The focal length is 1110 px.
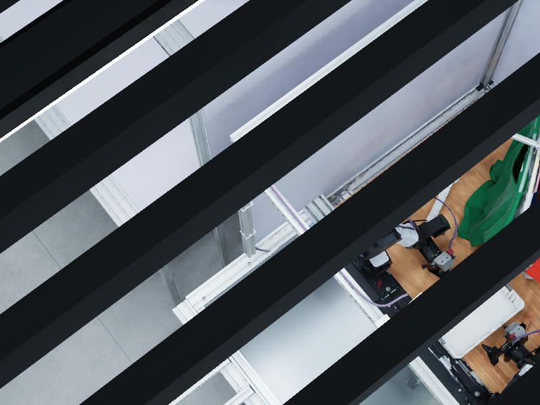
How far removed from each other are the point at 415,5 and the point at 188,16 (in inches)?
48.94

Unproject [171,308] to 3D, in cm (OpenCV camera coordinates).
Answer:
(-39.5, 42.3, 443.0)

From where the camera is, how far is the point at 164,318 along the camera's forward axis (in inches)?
173.89

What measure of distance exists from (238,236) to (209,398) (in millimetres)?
667

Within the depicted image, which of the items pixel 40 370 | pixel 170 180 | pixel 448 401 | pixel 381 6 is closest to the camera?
pixel 448 401

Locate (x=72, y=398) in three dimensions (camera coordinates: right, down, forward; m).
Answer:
(-0.772, 0.764, 4.320)

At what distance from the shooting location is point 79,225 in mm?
4552

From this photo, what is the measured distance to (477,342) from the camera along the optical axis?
3510mm

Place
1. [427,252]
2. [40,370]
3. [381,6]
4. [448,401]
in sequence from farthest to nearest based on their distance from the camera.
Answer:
[40,370]
[427,252]
[381,6]
[448,401]

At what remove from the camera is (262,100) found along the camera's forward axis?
3.169 meters

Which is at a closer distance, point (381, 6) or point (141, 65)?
point (381, 6)

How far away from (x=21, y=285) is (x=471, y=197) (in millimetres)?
1869

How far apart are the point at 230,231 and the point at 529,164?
5.133 ft

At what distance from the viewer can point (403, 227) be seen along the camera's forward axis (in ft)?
10.936

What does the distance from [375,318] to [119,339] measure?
1.932m

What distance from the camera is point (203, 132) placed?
3.080 meters

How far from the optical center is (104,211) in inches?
179.90

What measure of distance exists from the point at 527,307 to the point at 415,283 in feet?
1.229

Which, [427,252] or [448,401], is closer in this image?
[448,401]

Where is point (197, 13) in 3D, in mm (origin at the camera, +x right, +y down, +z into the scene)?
(-261, -683, 4005)

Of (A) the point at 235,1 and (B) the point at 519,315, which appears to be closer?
(B) the point at 519,315

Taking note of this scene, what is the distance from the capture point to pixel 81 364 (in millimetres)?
4362

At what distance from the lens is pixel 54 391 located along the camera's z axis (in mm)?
4329
